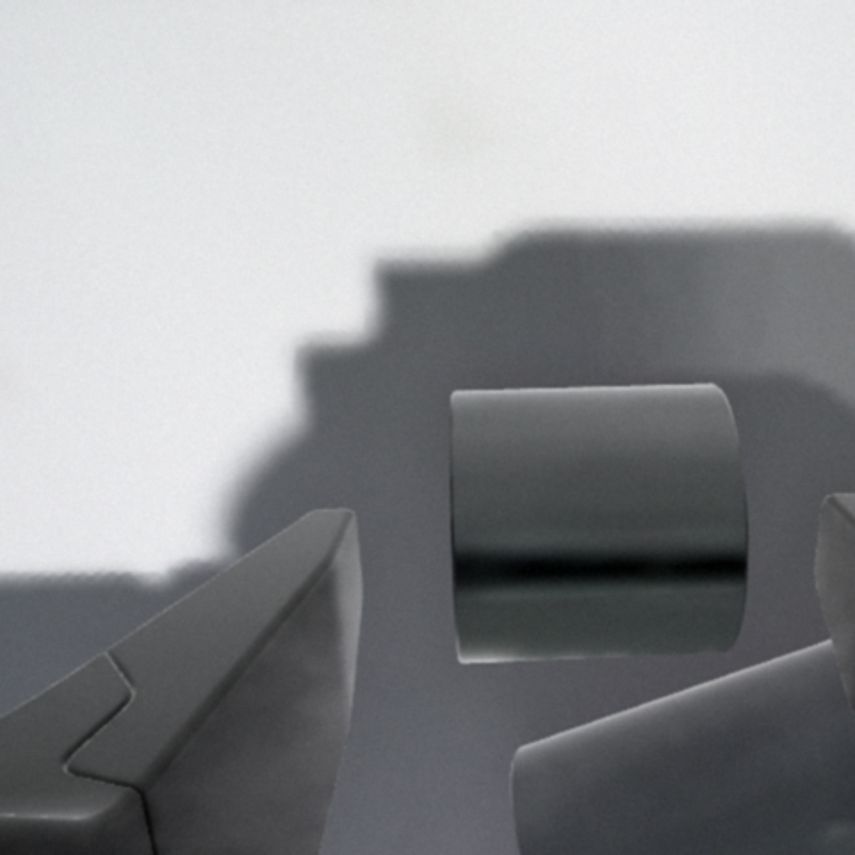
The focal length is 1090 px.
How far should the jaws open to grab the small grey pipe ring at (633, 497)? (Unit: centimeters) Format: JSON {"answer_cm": 2.8}
